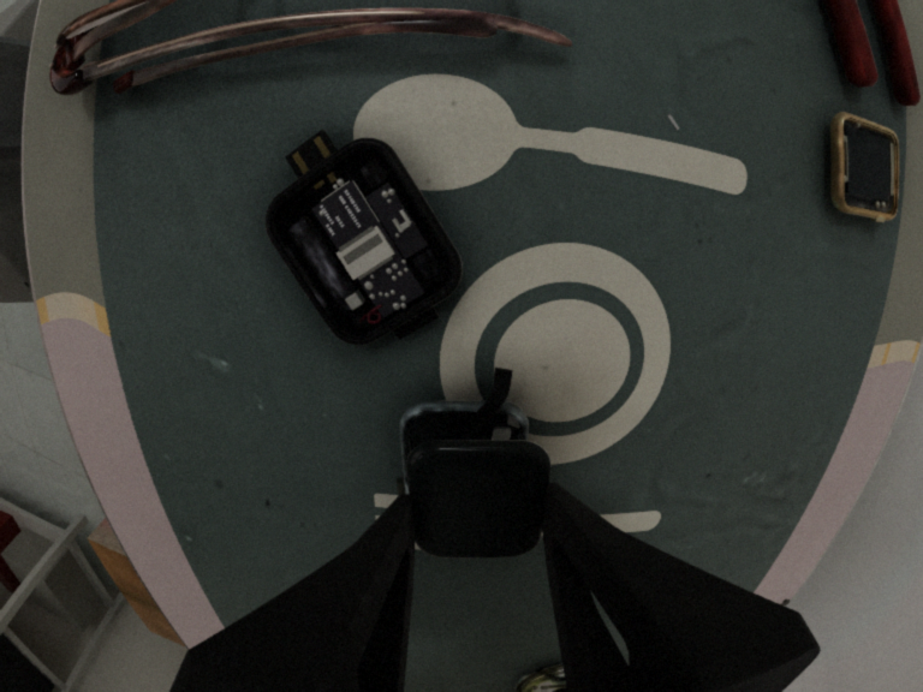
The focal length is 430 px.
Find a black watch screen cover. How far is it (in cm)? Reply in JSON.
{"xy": [463, 507], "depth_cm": 10.4}
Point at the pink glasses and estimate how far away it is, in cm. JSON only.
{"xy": [429, 17], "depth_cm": 7.8}
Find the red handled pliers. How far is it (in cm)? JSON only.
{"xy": [855, 73], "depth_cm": 7.9}
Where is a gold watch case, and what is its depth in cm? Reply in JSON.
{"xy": [874, 178], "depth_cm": 9.3}
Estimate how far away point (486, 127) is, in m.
0.101
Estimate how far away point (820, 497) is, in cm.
15.4
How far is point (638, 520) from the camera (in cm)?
15.0
